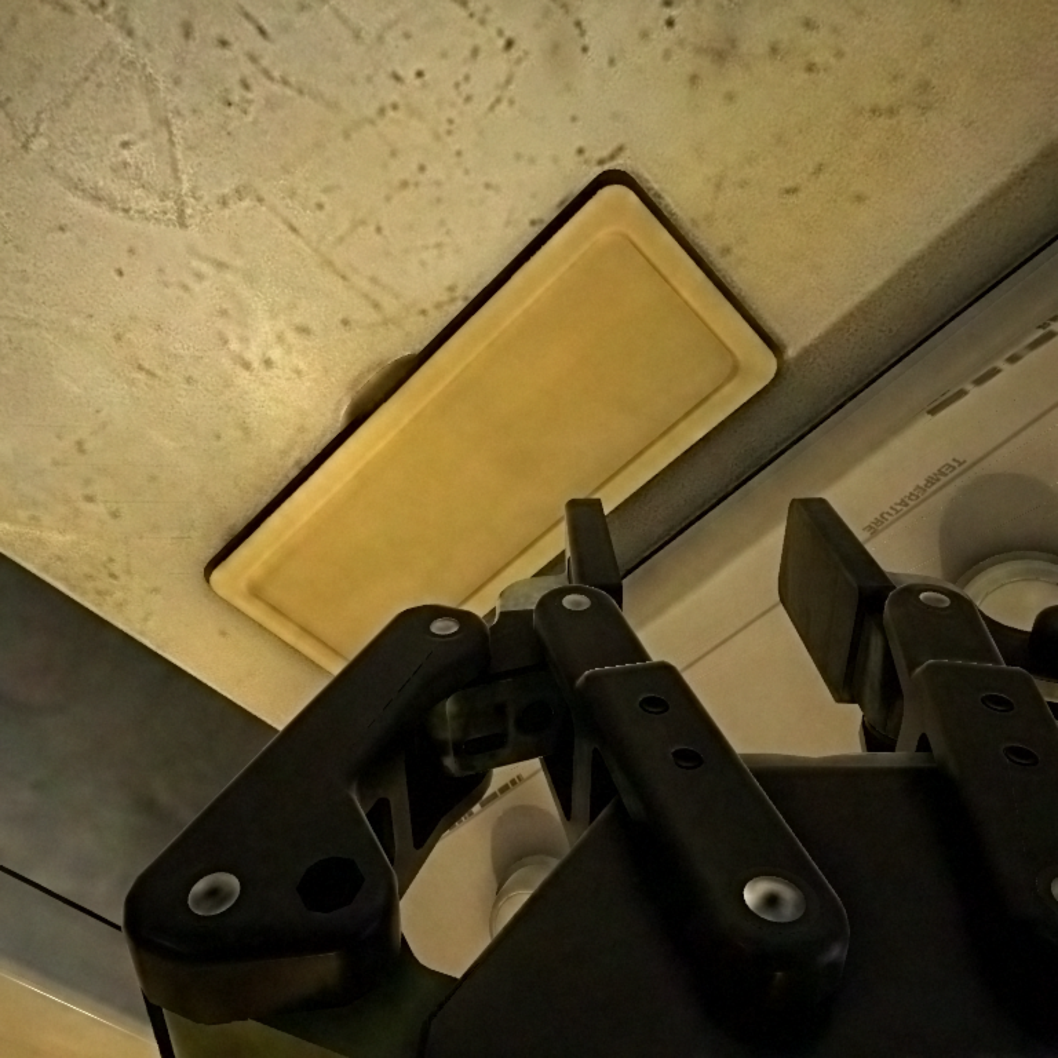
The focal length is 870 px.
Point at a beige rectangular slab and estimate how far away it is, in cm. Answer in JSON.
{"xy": [492, 419], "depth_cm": 31.4}
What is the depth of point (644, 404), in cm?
31.2
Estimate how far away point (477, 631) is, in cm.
11.5
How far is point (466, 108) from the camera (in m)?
0.267
